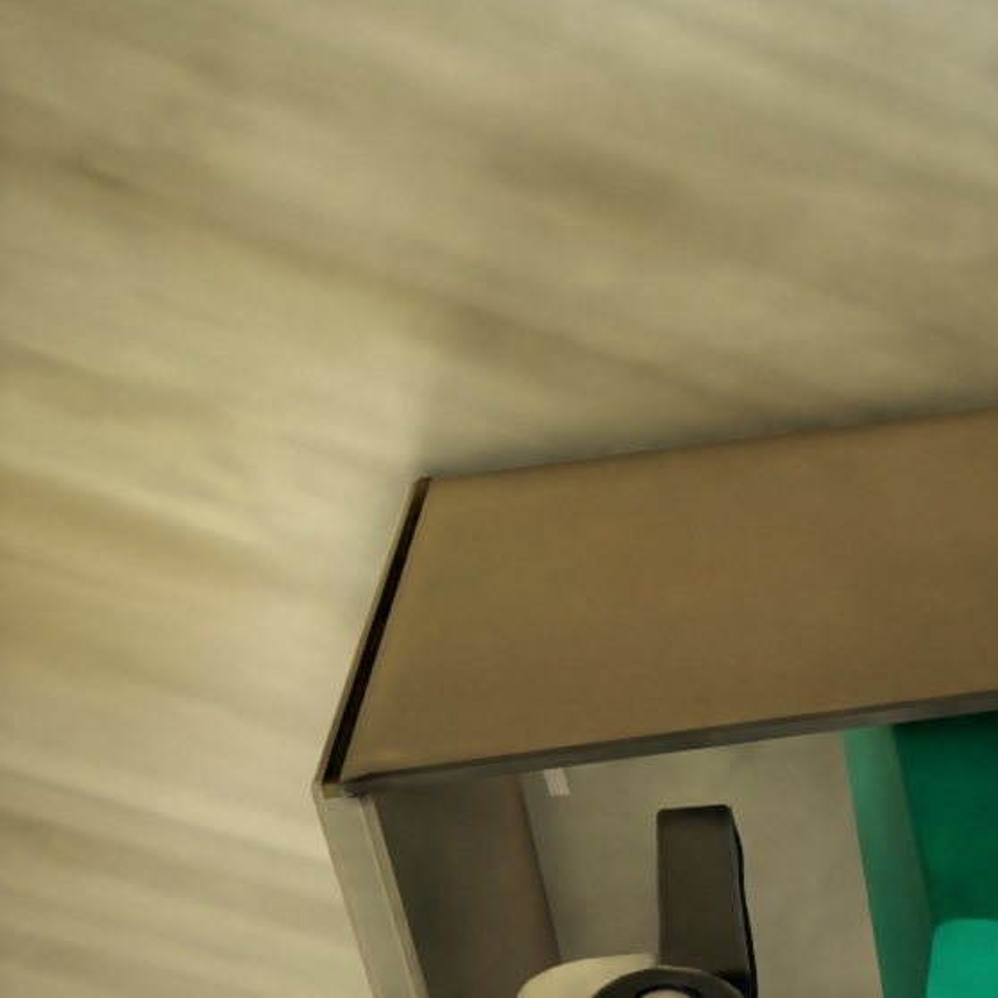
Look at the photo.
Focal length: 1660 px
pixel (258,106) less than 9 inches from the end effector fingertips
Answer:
Yep.
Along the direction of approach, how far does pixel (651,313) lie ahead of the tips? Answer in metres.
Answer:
Roughly 0.065 metres.
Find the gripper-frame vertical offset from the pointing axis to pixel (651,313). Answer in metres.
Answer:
The gripper should go 0.050 metres up.
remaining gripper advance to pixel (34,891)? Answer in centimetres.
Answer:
It's 9.2 centimetres.
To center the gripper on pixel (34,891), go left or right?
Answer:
Left!
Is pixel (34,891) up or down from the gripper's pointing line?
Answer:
Shift down.
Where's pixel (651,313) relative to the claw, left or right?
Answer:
I'd say left.
